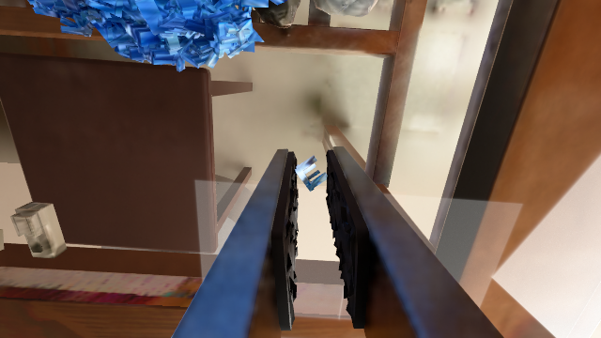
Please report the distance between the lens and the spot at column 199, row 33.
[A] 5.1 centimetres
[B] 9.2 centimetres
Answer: B
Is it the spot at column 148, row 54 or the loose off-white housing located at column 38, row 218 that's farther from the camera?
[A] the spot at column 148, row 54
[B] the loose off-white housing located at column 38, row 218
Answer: B
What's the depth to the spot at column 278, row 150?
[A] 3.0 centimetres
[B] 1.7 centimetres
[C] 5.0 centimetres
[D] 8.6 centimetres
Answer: D
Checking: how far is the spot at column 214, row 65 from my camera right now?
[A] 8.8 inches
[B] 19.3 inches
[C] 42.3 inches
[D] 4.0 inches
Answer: D
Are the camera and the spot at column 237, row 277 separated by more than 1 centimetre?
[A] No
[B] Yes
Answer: B
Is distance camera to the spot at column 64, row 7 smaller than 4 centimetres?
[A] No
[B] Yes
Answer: A
